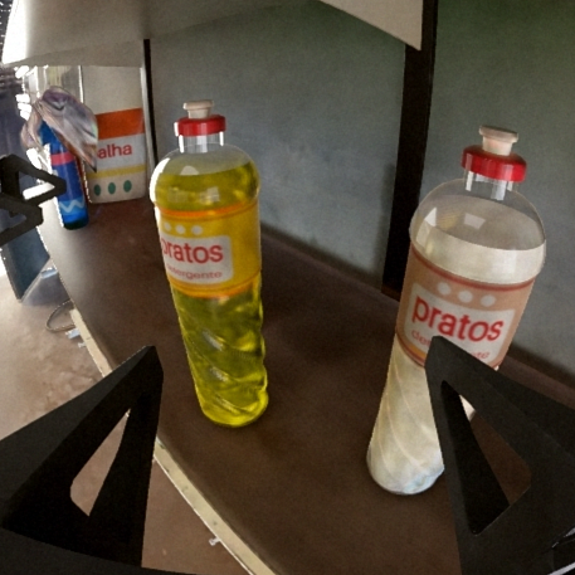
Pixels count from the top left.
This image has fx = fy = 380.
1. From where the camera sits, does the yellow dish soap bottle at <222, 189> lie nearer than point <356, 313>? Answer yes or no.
yes
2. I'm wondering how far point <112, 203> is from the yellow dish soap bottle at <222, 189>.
The distance is about 66.6 cm.
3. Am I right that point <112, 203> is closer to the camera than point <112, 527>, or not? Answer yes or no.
no
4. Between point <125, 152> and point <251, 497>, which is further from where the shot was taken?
Point <125, 152> is the farther one.
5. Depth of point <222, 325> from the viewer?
Around 22.8 cm.
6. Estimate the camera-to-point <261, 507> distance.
Its depth is about 23.2 cm.
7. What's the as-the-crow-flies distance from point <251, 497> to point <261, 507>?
About 1.1 cm, straight-line.
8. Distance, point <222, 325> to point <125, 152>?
It's about 62.2 cm.
